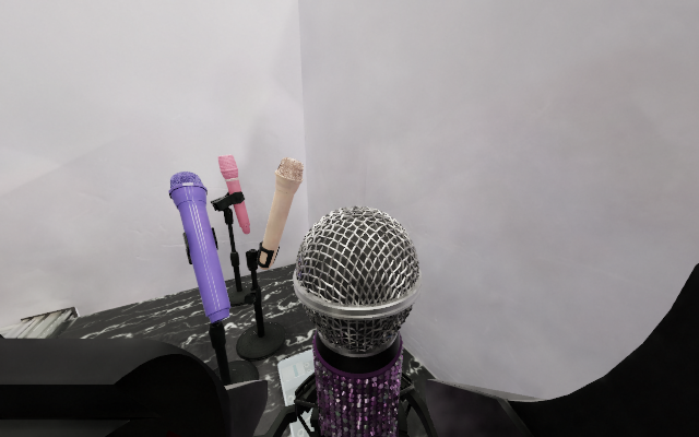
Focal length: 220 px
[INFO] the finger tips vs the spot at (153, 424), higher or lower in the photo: higher
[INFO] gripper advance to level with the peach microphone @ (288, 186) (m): 0.306
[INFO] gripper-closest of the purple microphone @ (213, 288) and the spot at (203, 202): purple microphone @ (213, 288)
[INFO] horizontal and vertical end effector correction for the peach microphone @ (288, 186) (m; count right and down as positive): -0.105, -0.072
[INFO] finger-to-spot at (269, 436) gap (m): 0.067
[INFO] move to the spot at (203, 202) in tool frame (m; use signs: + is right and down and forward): -0.227, -0.049, +0.258
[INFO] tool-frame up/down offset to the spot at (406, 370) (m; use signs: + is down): +0.310
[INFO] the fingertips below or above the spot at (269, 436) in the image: above
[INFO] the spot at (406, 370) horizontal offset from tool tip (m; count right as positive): +0.121
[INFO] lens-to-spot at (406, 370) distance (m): 0.466
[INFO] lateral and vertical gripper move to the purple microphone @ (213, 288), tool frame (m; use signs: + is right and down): -0.182, +0.058
